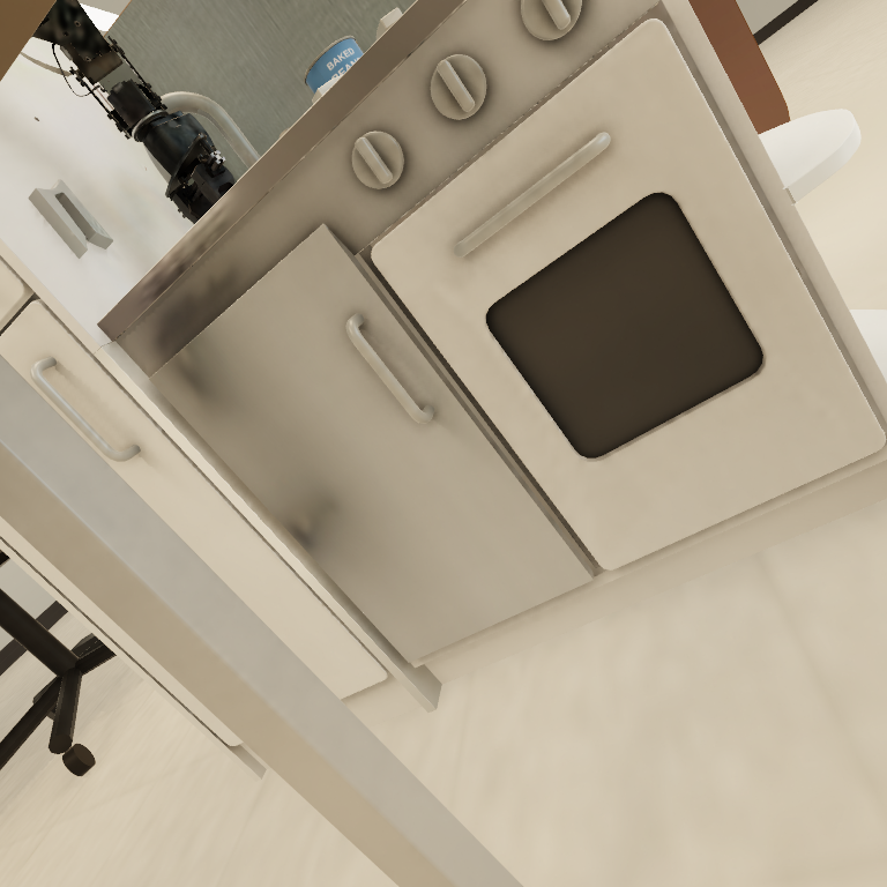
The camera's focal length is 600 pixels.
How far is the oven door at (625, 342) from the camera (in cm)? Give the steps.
Physical span ≈ 33.6 cm
Edges: (512, 130), (721, 520)
Span in pixels = √((721 − 512)² + (520 − 130)²) = 442 px
Depth = focal length × physical span ÷ span in pixels = 600 × 33.6 ÷ 442 = 45.6 cm
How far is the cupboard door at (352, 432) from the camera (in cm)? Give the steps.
Physical span ≈ 37.1 cm
Edges: (236, 301), (515, 614)
Span in pixels = √((515 − 236)² + (614 − 301)²) = 419 px
Depth = focal length × physical span ÷ span in pixels = 600 × 37.1 ÷ 419 = 53.1 cm
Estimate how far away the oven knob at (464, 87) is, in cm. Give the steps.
Physical span ≈ 3.6 cm
Edges: (431, 87), (486, 87)
Span in pixels = 486 − 431 = 55 px
Depth = focal length × physical span ÷ span in pixels = 600 × 3.6 ÷ 55 = 39.3 cm
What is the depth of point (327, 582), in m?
0.60
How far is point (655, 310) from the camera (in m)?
0.43
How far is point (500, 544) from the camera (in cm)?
53.6
